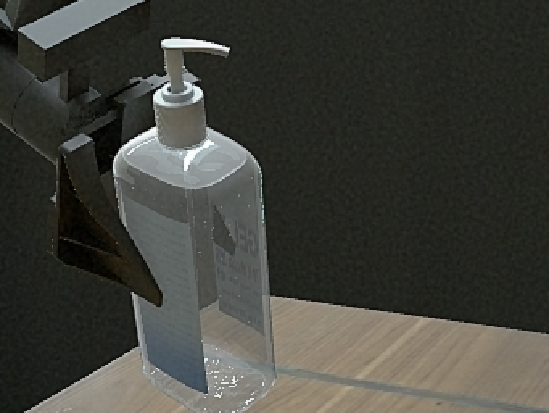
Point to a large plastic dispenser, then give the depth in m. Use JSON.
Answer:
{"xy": [229, 325], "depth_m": 0.832}

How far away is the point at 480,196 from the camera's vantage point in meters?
2.481

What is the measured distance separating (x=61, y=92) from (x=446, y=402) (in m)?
0.440

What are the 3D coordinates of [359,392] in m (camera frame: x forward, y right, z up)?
(1.110, 0.073, -0.160)

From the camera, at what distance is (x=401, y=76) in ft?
8.116

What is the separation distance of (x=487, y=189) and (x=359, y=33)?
15.24 inches

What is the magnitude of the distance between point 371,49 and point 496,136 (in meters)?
0.295

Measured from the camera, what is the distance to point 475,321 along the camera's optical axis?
253.1cm

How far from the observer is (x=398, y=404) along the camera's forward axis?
1.086 m

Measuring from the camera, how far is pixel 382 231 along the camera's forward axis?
256.7cm

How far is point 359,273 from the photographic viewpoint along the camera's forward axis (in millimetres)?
2610

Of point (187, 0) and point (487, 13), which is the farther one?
point (187, 0)

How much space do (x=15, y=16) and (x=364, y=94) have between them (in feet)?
5.602

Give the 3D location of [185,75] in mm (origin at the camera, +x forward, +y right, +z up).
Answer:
(862, -59, 87)

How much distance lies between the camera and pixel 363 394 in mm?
1107

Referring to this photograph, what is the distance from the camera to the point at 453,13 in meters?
2.431
